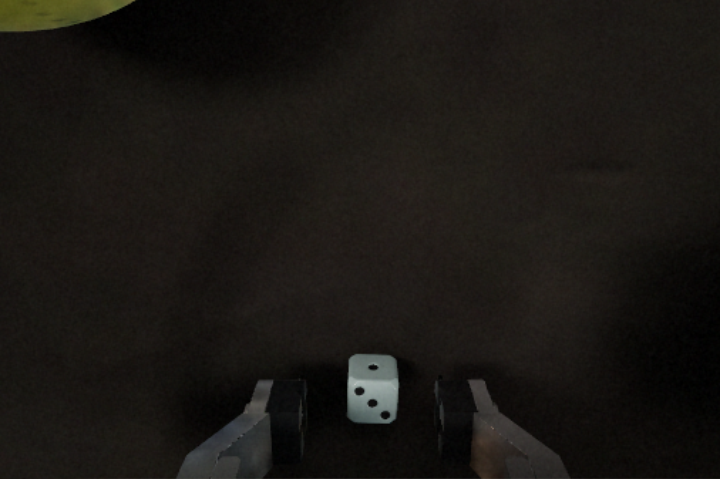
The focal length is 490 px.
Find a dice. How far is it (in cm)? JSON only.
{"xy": [362, 393], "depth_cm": 15.3}
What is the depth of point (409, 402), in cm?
17.3
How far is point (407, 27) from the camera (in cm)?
14.0
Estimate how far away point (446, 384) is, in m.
0.15
